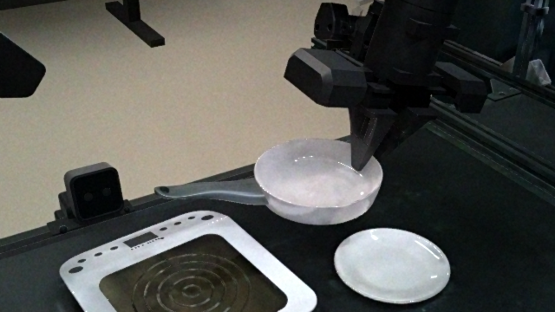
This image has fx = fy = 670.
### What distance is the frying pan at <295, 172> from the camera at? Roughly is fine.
61 cm.

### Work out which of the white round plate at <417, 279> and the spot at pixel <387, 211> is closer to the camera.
The white round plate at <417, 279>.

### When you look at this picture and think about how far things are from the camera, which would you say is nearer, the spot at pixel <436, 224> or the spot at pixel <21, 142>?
The spot at pixel <436, 224>.

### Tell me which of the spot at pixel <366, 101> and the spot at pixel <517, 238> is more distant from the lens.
The spot at pixel <517, 238>.

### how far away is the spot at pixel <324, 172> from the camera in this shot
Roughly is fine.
61 cm.

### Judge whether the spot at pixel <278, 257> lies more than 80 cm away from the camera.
No.

